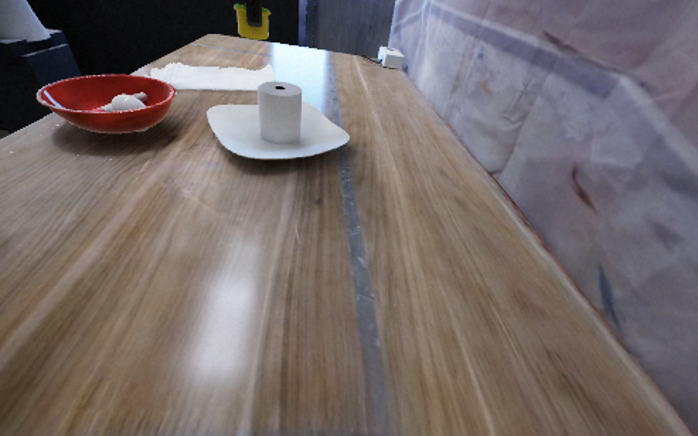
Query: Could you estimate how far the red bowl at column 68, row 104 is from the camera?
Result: Around 0.412 metres
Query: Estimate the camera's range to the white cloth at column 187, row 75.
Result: Around 0.637 metres
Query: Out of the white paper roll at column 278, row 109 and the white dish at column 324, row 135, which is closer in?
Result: The white paper roll
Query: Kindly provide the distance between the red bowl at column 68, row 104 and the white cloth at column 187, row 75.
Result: Around 0.280 metres
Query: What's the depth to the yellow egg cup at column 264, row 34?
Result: Around 0.430 metres
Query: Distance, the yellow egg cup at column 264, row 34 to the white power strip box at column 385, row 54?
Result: Around 0.700 metres
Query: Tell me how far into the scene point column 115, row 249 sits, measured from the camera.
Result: Around 0.266 metres
